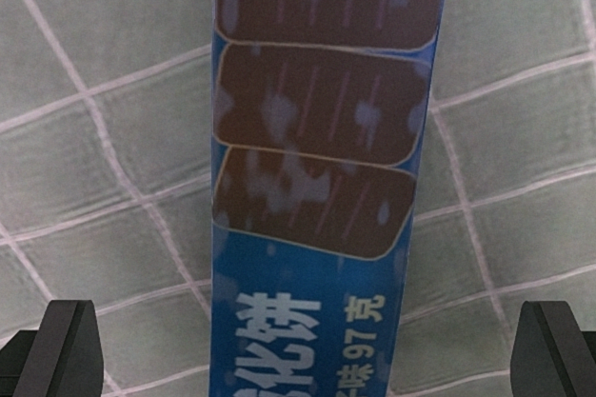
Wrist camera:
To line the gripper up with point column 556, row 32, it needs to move 0.070 m to the right.
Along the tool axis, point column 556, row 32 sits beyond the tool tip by 0.096 m.
